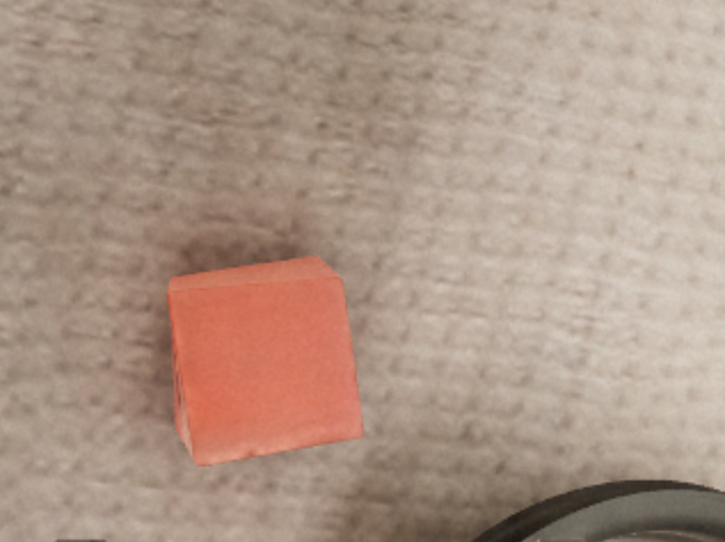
What depth does the camera see the spot at pixel [495, 30] at? (in cm) Answer in a sentence.
The camera is 30.6 cm from the spot at pixel [495, 30].
Can you tell me which is farther away, the red orange cube at [282, 369] or the spot at pixel [646, 424]? Tell me briefly.
Farther: the spot at pixel [646, 424]
What's the camera depth reading for the spot at pixel [639, 287]? (in cm) Answer in a sentence.
It's about 32.2 cm away.
